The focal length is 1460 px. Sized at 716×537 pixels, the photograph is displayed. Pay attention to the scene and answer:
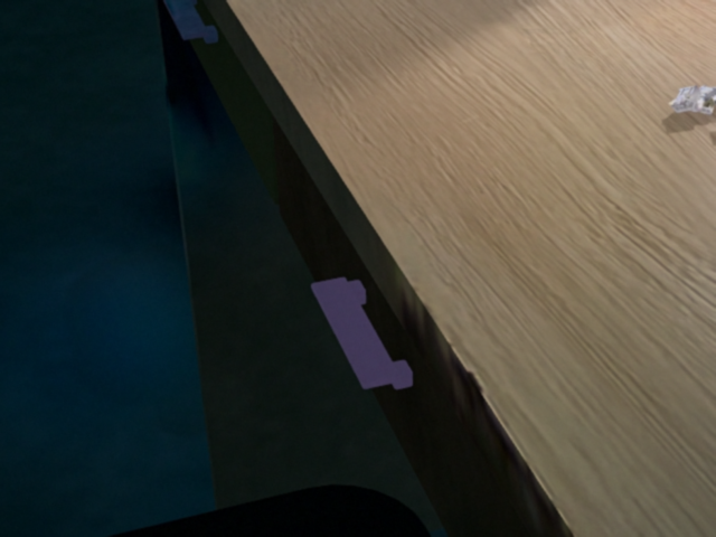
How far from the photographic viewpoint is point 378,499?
1031 millimetres

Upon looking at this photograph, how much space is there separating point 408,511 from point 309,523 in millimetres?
70

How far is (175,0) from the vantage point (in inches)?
36.70

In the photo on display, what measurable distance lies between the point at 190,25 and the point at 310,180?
0.746 ft

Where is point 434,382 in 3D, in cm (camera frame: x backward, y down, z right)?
(-56.3, 4.4, 3.0)

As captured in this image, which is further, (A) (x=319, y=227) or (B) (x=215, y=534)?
(B) (x=215, y=534)

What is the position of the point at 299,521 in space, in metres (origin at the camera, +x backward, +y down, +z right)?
(-1.015, 0.176, -0.041)

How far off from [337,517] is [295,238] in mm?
306

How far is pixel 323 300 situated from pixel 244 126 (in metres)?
0.26

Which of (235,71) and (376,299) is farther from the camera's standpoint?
(235,71)

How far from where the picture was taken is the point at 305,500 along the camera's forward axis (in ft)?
3.39

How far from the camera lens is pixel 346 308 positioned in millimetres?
630

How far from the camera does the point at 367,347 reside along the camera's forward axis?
60.5 cm

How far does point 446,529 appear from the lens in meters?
0.59

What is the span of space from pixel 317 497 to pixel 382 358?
0.46 m

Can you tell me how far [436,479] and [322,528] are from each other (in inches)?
17.12

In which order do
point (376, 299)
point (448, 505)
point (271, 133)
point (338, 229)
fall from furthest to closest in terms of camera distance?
point (271, 133)
point (338, 229)
point (376, 299)
point (448, 505)

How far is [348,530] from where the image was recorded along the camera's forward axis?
1005mm

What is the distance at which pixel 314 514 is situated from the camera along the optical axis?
1.02 metres

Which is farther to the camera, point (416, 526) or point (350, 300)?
point (416, 526)

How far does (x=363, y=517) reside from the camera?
3.334ft

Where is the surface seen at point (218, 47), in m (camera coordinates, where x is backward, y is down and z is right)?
(-0.900, -0.136, -0.086)

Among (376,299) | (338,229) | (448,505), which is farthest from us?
(338,229)
